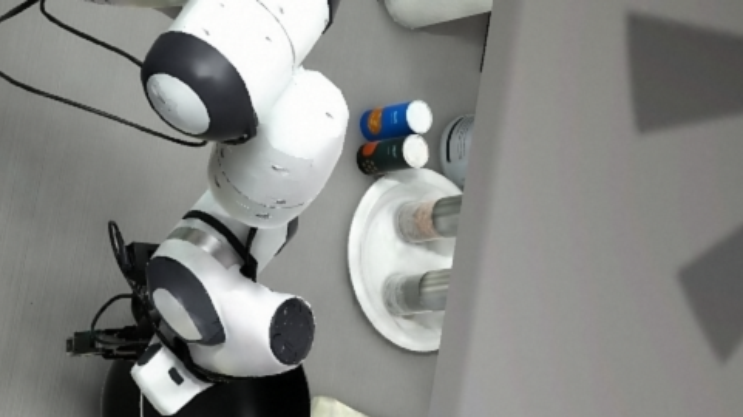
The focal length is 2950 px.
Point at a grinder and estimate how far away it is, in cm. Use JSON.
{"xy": [408, 283], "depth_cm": 358.1}
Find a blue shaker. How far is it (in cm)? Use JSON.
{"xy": [410, 121], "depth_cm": 354.3}
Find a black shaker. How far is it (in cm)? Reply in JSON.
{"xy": [397, 158], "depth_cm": 354.2}
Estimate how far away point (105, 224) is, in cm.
336.1
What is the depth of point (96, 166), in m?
3.358
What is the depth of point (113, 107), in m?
3.378
